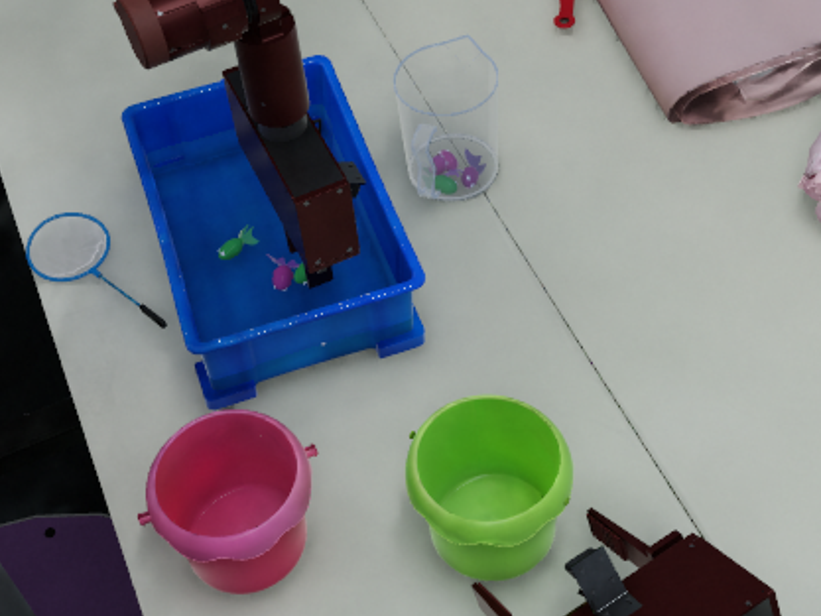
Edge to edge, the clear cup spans 0.09 meters.
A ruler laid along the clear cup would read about 0.14 meters.
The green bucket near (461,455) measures 0.11 meters across.
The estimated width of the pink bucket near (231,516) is 0.12 meters.
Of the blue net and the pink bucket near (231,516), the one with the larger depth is the blue net.
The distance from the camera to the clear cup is 1.29 meters.
